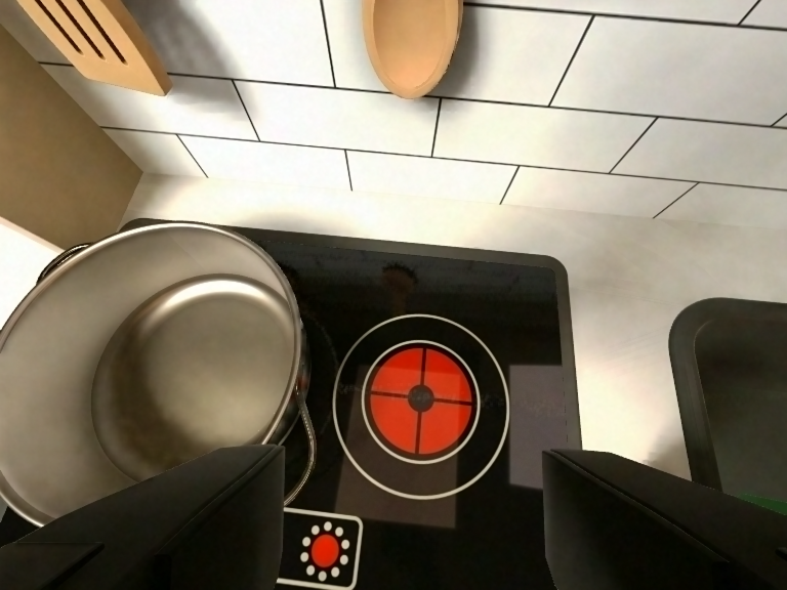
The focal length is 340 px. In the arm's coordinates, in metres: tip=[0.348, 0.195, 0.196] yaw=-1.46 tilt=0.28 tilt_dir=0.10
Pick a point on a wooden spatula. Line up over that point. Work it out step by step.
Wooden spatula: at (115, 40)
Spot straight below the gripper: (401, 454)
Gap right in the picture ≈ -0.100 m
Gap up in the picture ≈ 0.139 m
Picture right, in the arm's axes = (cos(yaw), sin(yaw)) = (cos(-1.46), sin(-1.46)) = (0.111, -0.994)
Picture up, in the arm's axes = (-sin(yaw), cos(yaw)) = (0.994, 0.111)
Move = gap right × picture right + gap up × picture up = -0.100 × (0.111, -0.994) + 0.139 × (0.994, 0.111) = (0.127, 0.115) m
New position = tip + move = (0.348, 0.195) + (0.127, 0.115) = (0.475, 0.310) m
Distance to move = √(0.127² + 0.115²) = 0.171 m
Lined up before moving (within 0.02 m)? 0.171 ≥ 0.02, so no
